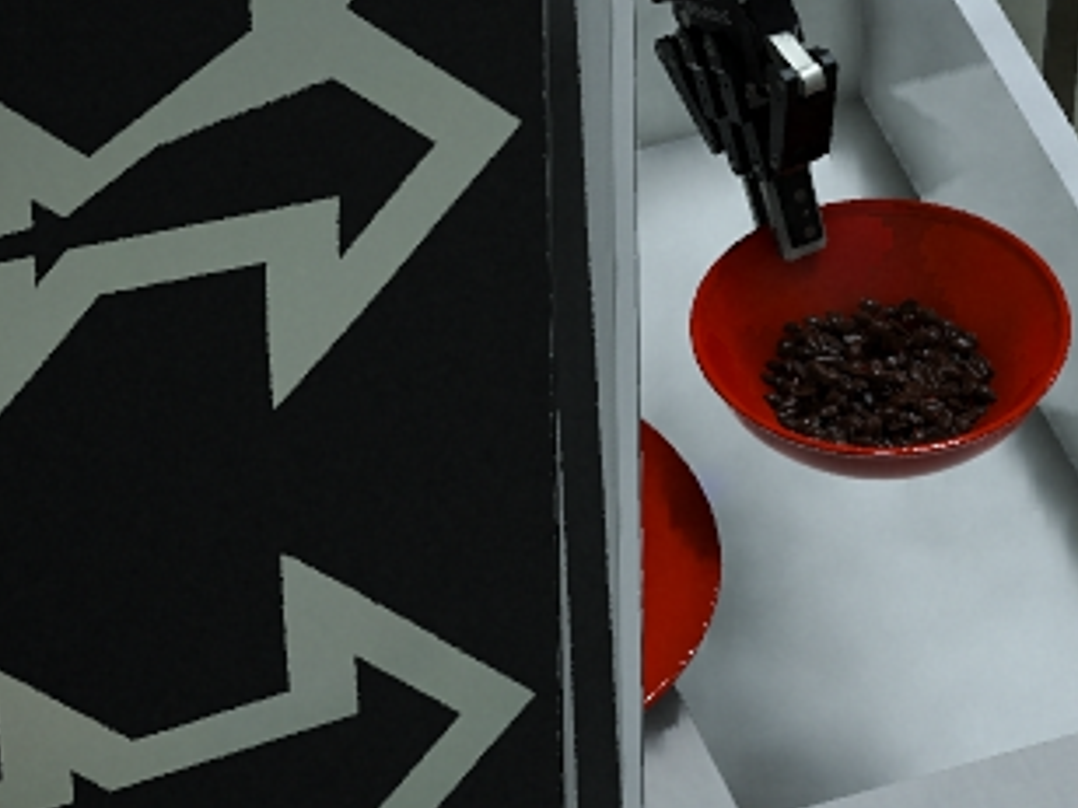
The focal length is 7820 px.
**Question:** will need to grip the red bowl at (848, 323), how wide is it
I need it in m.
**Answer:** Looks like 0.16 metres.

**Question:** Please report the distance between the lens and the red bowl at (848, 323). I need it in m.
**Answer:** Around 3.31 metres.

